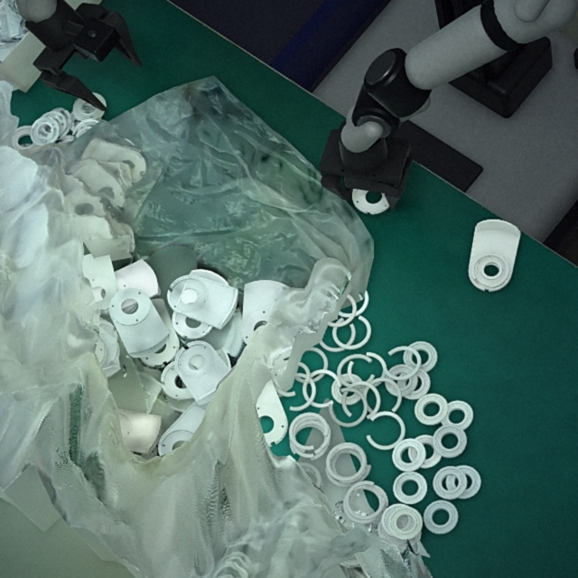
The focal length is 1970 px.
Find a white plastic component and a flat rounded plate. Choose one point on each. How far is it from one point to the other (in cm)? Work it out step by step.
White plastic component: at (499, 237), depth ≈ 246.6 cm
Flat rounded plate: at (151, 339), depth ≈ 246.7 cm
Gap in the image plane ≈ 45.3 cm
Depth gap = 246.7 - 246.6 = 0.1 cm
Total distance = √(gap in the image plane² + depth gap²) = √(45.3² + 0.1²) = 45.3 cm
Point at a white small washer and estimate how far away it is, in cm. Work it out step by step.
Pixel: (461, 407)
Opposite edges: (448, 411), (472, 420)
Size in pixels = √((472 - 448)² + (420 - 411)²) = 26 px
Real size ≈ 3.2 cm
Distance = focal length × real size / size in pixels = 1970 × 3.2 / 26 = 242.5 cm
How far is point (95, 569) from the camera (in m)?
2.386
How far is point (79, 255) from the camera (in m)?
2.449
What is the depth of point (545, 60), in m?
3.203
